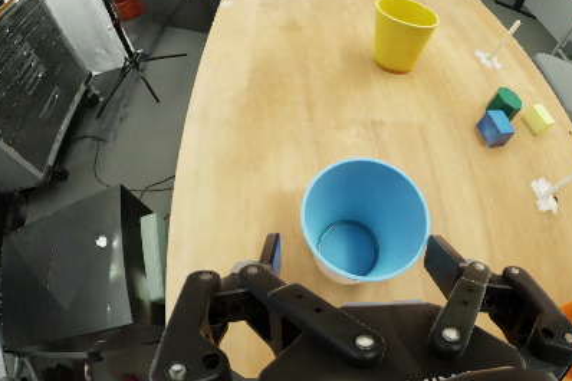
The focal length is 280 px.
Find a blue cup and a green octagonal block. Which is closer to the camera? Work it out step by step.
Blue cup: at (372, 226), depth ≈ 23.5 cm
Green octagonal block: at (509, 107), depth ≈ 27.2 cm
Comparison: 23.5 < 27.2
Answer: blue cup
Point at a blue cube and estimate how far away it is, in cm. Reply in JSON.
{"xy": [493, 130], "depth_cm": 27.1}
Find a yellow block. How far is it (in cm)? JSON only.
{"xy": [532, 120], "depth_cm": 29.6}
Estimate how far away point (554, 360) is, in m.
0.063
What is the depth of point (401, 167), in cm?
27.2
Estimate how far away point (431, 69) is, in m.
0.334
